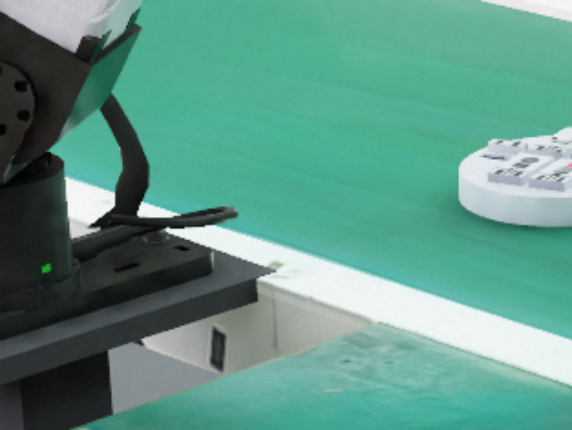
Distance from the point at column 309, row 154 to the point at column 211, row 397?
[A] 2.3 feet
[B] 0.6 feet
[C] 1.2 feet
[C]

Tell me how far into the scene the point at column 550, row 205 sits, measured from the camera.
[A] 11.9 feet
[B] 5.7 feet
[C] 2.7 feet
[B]

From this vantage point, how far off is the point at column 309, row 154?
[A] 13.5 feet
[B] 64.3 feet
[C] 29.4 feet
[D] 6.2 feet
[D]

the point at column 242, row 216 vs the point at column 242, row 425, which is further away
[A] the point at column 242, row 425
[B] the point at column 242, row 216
[B]

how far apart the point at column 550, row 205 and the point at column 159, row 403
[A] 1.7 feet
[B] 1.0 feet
[B]

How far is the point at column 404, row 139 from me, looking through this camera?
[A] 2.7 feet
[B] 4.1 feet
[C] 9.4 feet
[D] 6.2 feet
[D]

